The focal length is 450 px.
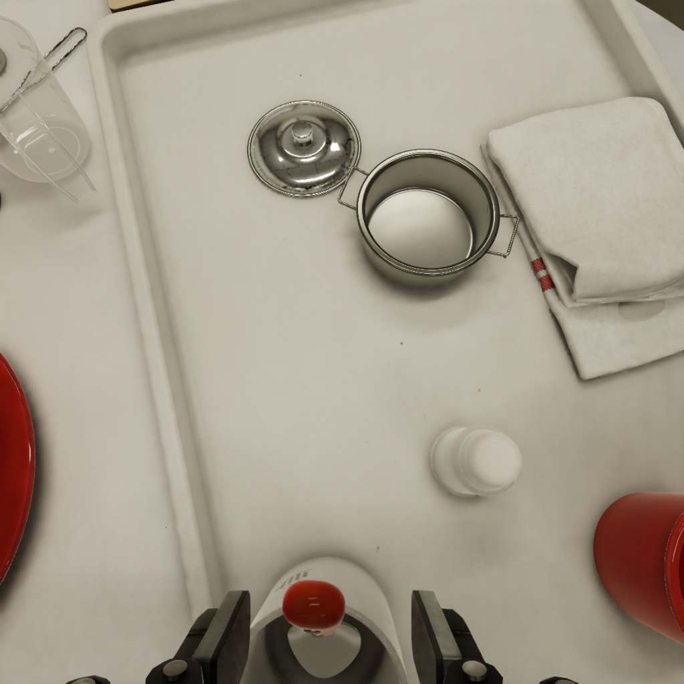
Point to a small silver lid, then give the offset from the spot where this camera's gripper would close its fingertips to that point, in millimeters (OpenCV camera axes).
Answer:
[294, 146], offset (-33, -245, 208)

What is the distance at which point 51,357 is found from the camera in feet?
1.077

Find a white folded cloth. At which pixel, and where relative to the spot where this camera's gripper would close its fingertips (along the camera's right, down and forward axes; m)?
(596, 161), offset (0.201, -0.230, 0.200)

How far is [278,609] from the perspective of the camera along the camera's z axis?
19.6cm

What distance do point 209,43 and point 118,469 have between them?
0.366 m

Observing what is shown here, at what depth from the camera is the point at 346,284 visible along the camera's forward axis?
13.30 inches

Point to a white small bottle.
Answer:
(457, 452)

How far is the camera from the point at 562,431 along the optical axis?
0.310m

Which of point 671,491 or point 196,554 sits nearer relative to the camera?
point 196,554

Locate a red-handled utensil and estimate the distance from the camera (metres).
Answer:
(314, 628), 0.122 metres

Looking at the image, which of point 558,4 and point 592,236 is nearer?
point 592,236

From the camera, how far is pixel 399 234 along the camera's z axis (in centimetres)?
34.7

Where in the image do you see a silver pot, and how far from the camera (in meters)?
(406, 222), 0.350 meters

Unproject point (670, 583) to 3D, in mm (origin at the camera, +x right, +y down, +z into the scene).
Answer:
(155, 114, 213)

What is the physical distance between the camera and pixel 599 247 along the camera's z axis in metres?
0.318

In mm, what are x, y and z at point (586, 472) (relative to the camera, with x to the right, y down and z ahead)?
(164, 88, 302)

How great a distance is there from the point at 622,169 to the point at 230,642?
1.299 ft

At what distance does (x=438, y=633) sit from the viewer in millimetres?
120

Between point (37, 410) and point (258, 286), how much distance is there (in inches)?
7.02

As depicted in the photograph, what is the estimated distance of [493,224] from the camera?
0.308m

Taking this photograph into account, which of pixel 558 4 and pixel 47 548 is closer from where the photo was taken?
pixel 47 548

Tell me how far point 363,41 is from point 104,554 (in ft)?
1.492
